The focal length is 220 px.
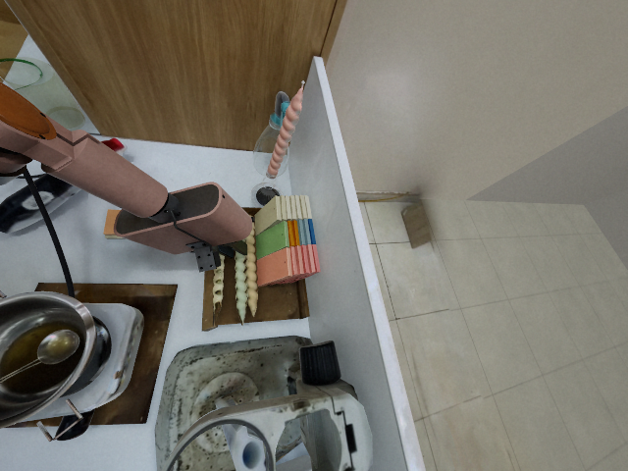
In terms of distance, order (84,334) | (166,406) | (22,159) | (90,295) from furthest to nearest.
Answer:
(90,295) → (166,406) → (84,334) → (22,159)

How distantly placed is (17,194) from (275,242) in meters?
0.411

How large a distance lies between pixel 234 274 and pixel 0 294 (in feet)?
0.846

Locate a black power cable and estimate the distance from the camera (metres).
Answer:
(47, 222), 0.322 metres

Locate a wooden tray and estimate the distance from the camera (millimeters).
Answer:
[271, 295], 415 millimeters

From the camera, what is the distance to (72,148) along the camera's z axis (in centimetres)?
17.1

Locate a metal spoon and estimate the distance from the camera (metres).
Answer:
(47, 354), 0.255 metres

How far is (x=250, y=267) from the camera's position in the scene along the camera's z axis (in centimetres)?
40.5

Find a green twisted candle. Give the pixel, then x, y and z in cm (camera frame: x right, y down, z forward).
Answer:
(239, 275), at (-13.4, 7.2, 39.4)

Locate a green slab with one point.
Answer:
(267,246)

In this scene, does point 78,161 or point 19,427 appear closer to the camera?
point 78,161

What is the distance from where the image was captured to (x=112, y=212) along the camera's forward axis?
40.3 centimetres

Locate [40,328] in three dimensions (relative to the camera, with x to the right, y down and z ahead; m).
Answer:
(-0.332, 0.113, 0.265)

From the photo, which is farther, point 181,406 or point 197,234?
point 181,406

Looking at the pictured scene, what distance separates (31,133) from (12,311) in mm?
234

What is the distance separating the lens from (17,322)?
0.255m

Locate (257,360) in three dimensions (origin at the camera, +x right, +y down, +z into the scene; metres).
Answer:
(-0.097, 0.216, 0.376)

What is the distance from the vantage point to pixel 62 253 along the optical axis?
0.329m

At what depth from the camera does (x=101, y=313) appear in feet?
1.002

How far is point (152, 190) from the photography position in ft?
0.736

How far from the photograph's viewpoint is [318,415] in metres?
0.231

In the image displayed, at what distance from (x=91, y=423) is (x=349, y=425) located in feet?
1.202
